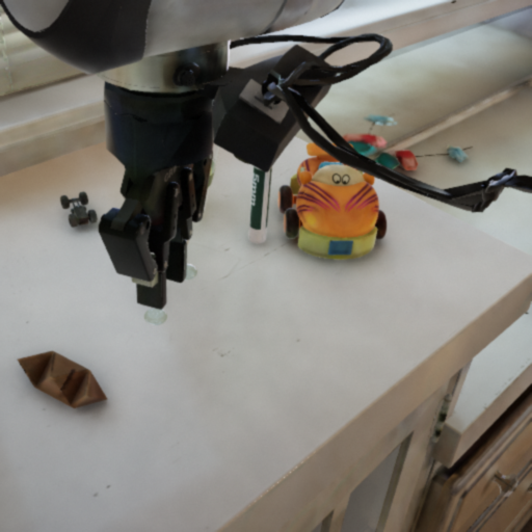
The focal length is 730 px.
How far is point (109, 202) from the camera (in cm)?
73.8
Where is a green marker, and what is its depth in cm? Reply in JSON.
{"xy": [263, 209], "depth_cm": 67.7}
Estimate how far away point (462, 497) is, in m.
0.898
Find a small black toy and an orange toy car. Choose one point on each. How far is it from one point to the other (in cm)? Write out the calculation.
Small black toy: at (78, 218), depth ~ 68.9 cm
Orange toy car: at (345, 233), depth ~ 67.4 cm
Difference in the image plane ~ 25.0 cm
Depth difference = 68.9 - 67.4 = 1.5 cm
Total distance = sqrt(difference in the image plane**2 + depth difference**2) = sqrt(25.0**2 + 1.5**2) = 25.0 cm
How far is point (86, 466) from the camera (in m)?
0.481
